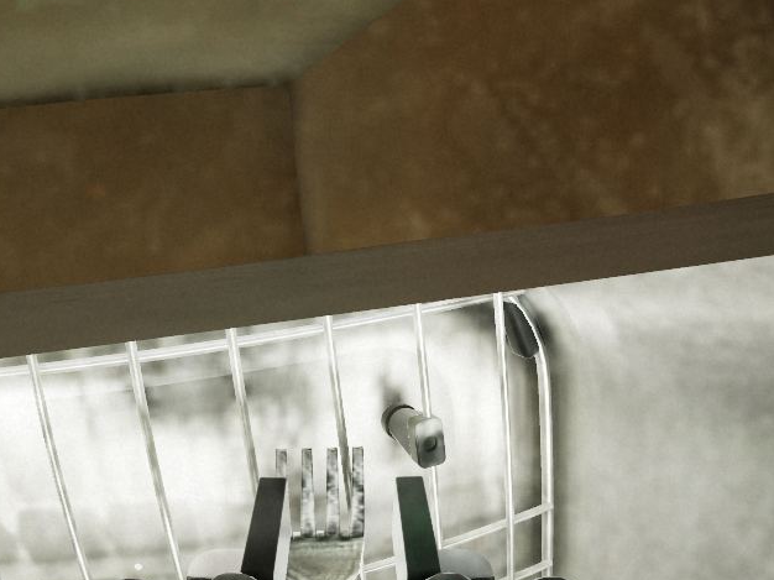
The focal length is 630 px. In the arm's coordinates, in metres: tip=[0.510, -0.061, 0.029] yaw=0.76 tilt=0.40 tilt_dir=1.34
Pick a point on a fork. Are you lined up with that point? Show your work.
Fork: at (339, 557)
Where the gripper would land: (334, 497)
Error right in the image ≈ 0.006 m
Error up in the image ≈ -0.027 m
Image right, in the arm's axes = (cos(yaw), sin(yaw)) = (cos(0.76), sin(0.76)) = (0.725, 0.689)
Image up, in the arm's axes = (-sin(yaw), cos(yaw)) = (-0.689, 0.725)
Move = error right · image right + error up · image up = 0.006 · (0.725, 0.689) + (-0.027) · (-0.689, 0.725) = (0.023, -0.015) m
Target = tip + move = (0.510, -0.061) + (0.023, -0.015) = (0.533, -0.076) m
Distance to move = √(0.023² + (-0.015)²) = 0.027 m
Lined up (within 0.02 m)? 0.027 ≥ 0.02, so no
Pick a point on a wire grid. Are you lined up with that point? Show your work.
Wire grid: at (519, 324)
Where the gripper would land: (334, 497)
Error right in the image ≈ 0.068 m
Error up in the image ≈ 0.041 m
Image right, in the arm's axes = (cos(yaw), sin(yaw)) = (cos(0.76), sin(0.76)) = (0.725, 0.689)
Image up, in the arm's axes = (-sin(yaw), cos(yaw)) = (-0.689, 0.725)
Move = error right · image right + error up · image up = 0.068 · (0.725, 0.689) + 0.041 · (-0.689, 0.725) = (0.021, 0.077) m
Target = tip + move = (0.510, -0.061) + (0.021, 0.077) = (0.531, 0.016) m
Distance to move = √(0.021² + 0.077²) = 0.080 m
Lined up (within 0.02 m)? 0.080 ≥ 0.02, so no
